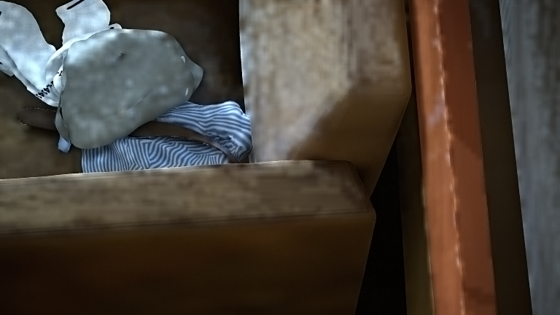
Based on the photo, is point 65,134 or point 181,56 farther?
point 181,56

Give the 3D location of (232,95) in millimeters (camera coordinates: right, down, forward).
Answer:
(-79, -102, 2252)

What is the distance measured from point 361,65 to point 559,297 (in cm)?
53.0

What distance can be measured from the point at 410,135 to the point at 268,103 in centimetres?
37.3

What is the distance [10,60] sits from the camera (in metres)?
2.203

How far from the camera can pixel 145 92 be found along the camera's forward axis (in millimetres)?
2128

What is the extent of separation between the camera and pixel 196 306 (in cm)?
211.0

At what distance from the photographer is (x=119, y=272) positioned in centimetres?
196.2

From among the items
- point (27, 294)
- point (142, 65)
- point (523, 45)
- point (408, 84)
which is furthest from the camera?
point (142, 65)

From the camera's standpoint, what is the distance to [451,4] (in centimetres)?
171.1

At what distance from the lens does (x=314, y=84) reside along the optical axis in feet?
6.171

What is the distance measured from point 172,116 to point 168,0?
257 millimetres

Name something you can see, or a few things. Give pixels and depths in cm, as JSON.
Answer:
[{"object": "pale cap", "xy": [130, 92], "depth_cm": 212.1}]

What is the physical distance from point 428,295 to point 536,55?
67.2 centimetres

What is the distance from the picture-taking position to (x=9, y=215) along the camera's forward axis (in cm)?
187.6

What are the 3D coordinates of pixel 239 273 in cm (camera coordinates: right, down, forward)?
(-6.0, 17.3, 201.6)

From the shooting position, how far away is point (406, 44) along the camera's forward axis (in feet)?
6.051

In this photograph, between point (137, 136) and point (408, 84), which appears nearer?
point (408, 84)
